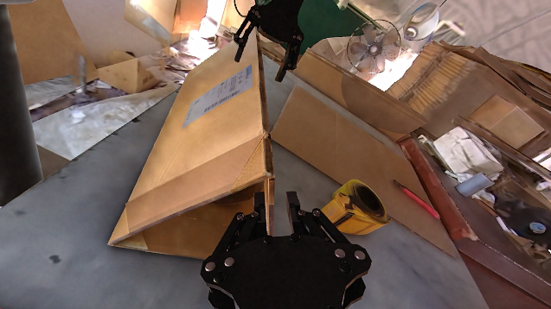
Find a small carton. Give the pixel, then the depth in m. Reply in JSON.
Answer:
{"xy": [496, 116], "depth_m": 0.992}

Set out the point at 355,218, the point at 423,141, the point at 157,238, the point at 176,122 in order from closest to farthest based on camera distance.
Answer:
the point at 157,238, the point at 176,122, the point at 355,218, the point at 423,141

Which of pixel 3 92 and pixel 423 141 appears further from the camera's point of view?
pixel 423 141

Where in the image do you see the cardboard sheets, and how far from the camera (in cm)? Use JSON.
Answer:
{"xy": [355, 93], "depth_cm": 103.7}

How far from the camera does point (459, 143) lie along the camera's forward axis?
104.7cm

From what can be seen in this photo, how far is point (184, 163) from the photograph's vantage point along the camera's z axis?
0.25 meters

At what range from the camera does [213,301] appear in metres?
0.12

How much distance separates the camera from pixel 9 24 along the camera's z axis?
259 millimetres

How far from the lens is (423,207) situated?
773 mm

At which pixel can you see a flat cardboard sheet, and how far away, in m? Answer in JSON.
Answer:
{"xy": [339, 143], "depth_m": 0.765}

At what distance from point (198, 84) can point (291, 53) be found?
0.656 feet

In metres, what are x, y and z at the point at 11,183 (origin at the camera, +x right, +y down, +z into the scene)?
(-0.499, 0.054, 0.376)

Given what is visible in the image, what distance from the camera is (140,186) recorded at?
0.910 feet

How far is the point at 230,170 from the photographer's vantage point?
0.20 meters

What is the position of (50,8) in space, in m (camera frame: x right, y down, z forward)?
(-1.294, -0.841, 1.149)

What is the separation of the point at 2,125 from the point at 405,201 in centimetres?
95.9

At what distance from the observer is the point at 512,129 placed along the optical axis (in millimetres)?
992

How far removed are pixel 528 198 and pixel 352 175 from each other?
0.86 meters

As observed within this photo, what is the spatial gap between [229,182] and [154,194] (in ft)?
0.38

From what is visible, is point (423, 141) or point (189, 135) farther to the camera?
point (423, 141)
